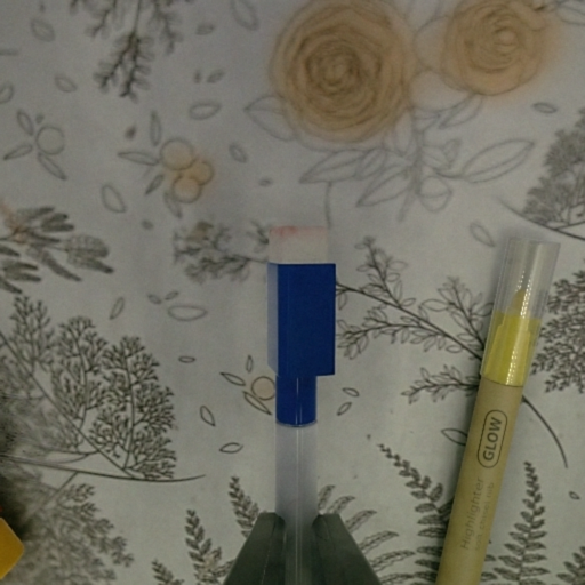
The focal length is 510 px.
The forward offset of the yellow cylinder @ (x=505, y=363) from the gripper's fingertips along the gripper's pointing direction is four centimetres.
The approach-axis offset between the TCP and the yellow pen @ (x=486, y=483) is two centimetres.
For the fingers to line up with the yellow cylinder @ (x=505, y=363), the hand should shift six centimetres right.
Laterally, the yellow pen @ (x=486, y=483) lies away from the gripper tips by five centimetres right.
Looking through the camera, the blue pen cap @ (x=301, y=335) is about ten centimetres away.
